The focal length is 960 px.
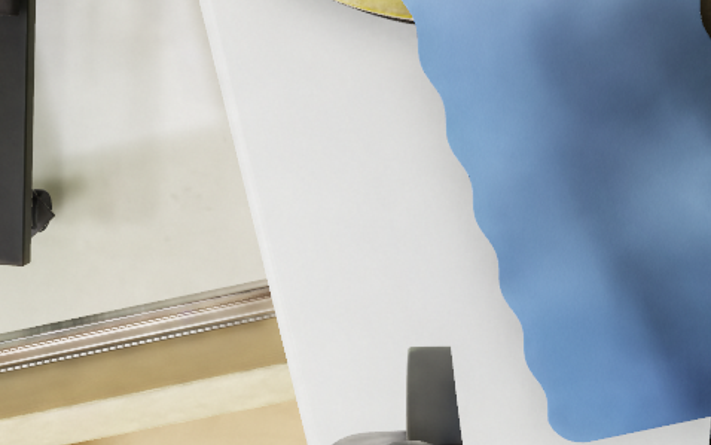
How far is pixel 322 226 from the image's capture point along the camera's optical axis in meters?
0.218

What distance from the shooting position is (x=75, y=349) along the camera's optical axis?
0.373m

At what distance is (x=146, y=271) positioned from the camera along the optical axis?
1.132 meters

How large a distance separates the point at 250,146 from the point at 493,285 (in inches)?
2.48

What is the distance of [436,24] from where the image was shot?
0.570 feet

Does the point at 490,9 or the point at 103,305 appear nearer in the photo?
the point at 490,9

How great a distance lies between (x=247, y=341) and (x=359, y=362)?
12.5 cm

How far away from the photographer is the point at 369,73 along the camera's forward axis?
8.28 inches

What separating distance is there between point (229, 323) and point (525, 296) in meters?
0.195

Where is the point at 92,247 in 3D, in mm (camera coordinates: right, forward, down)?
(-305, 1134, 28)

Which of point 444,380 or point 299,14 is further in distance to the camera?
point 299,14

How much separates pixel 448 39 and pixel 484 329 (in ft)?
0.241

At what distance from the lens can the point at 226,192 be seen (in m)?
1.105

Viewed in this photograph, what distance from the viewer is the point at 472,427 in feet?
0.728

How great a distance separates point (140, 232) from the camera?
3.689 ft

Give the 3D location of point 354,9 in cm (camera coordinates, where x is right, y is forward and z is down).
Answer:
(0.0, 20.8, -4.7)

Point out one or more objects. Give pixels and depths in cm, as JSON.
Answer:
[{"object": "blue board eraser", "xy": [634, 87], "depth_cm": 17.0}]

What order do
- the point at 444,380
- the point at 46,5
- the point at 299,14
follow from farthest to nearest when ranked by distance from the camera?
1. the point at 46,5
2. the point at 299,14
3. the point at 444,380
